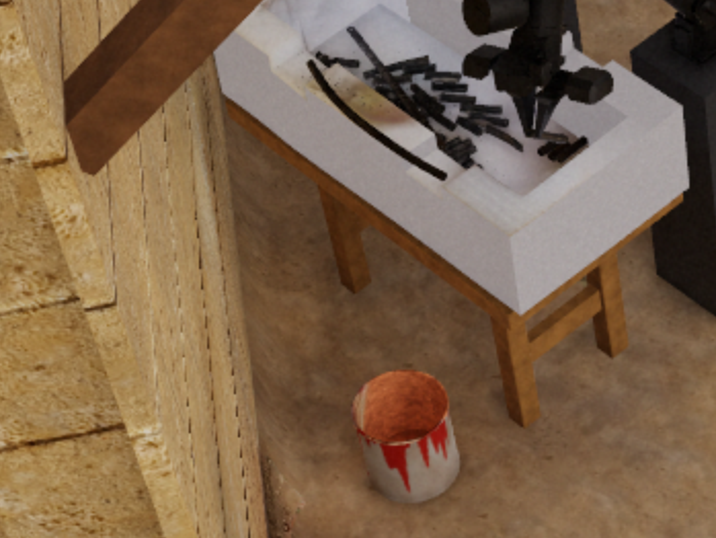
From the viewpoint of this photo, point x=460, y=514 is 3.8 meters away.
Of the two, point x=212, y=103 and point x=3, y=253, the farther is point x=212, y=103.
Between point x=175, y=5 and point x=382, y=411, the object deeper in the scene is point x=382, y=411.
